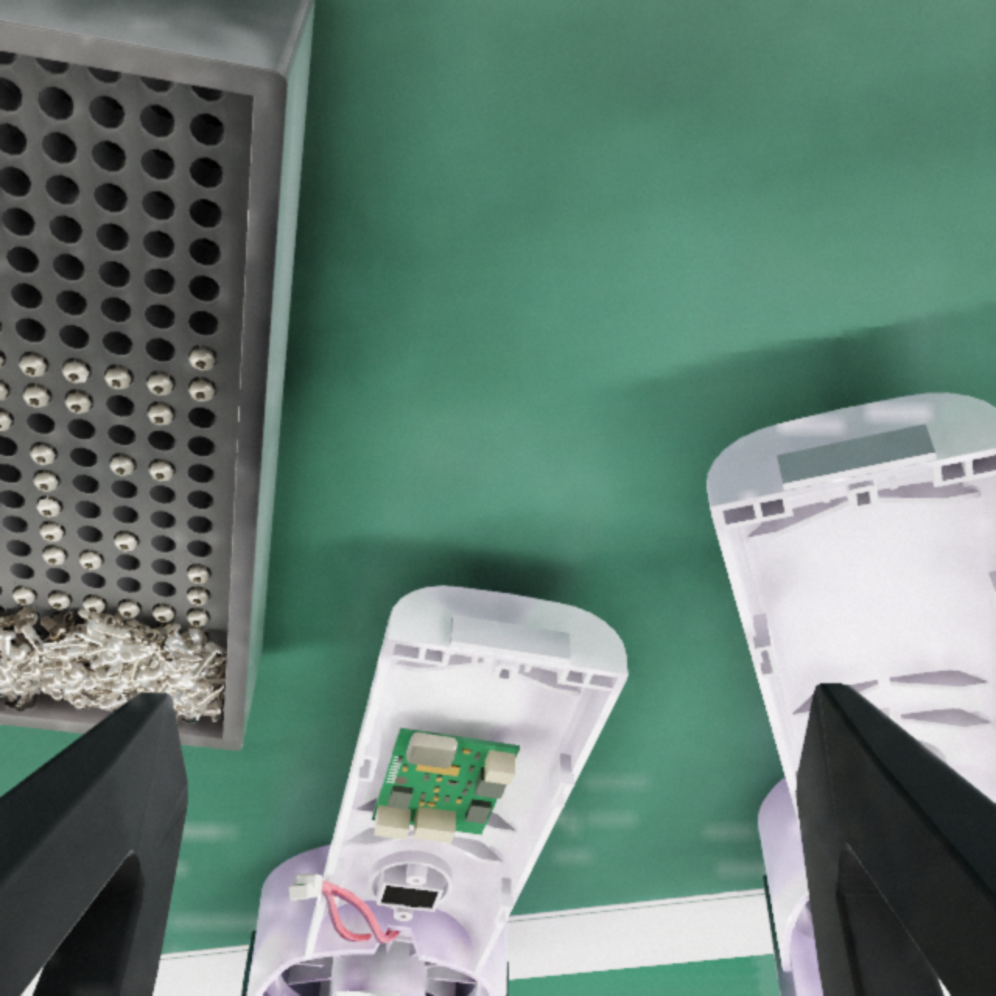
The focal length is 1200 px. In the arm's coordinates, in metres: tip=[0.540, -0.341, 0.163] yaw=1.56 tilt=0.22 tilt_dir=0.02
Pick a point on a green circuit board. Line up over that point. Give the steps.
Green circuit board: at (462, 800)
Spot straight below the gripper: (499, 254)
Error right in the image ≈ -0.006 m
Error up in the image ≈ -0.115 m
Image right, in the arm's axes = (cos(yaw), sin(yaw)) = (cos(1.56), sin(1.56)) = (0.011, 1.000)
Image up, in the arm's axes = (-sin(yaw), cos(yaw)) = (-1.000, 0.011)
Move = error right × image right + error up × image up = -0.006 × (0.011, 1.000) + (-0.115) × (-1.000, 0.011) = (0.115, -0.007) m
New position = tip + move = (0.540, -0.341) + (0.115, -0.007) = (0.655, -0.348) m
Distance to move = √(0.115² + (-0.007)²) = 0.115 m
Lined up to begin with (within 0.02 m)? 0.115 ≥ 0.02, so no
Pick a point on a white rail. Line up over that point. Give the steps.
White rail: at (571, 945)
Spot straight below the gripper: (499, 254)
Error right in the image ≈ 0.021 m
Error up in the image ≈ -0.226 m
Image right, in the arm's axes = (cos(yaw), sin(yaw)) = (cos(1.56), sin(1.56)) = (0.011, 1.000)
Image up, in the arm's axes = (-sin(yaw), cos(yaw)) = (-1.000, 0.011)
Move = error right × image right + error up × image up = 0.021 × (0.011, 1.000) + (-0.226) × (-1.000, 0.011) = (0.226, 0.019) m
New position = tip + move = (0.540, -0.341) + (0.226, 0.019) = (0.766, -0.322) m
Distance to move = √(0.226² + 0.019²) = 0.227 m
Lined up to begin with (within 0.02 m)? 0.227 ≥ 0.02, so no
